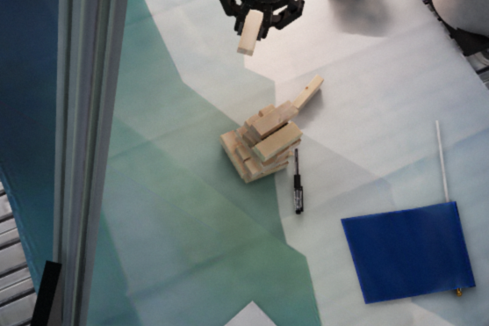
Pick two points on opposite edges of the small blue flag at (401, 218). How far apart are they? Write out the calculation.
Actual span ≈ 19.2 cm
Edges: (344, 232), (457, 206)
Apparent span = sqrt((457 - 344)^2 + (232 - 206)^2) = 116 px
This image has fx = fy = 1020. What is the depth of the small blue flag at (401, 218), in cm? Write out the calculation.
Depth = focal length * actual span / apparent span = 1020 * 19.2 / 116 = 168.8 cm
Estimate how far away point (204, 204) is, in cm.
156.2
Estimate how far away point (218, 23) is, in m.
1.725
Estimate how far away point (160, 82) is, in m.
1.654
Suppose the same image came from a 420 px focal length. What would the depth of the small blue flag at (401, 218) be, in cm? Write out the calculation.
Depth = focal length * actual span / apparent span = 420 * 19.2 / 116 = 69.5 cm
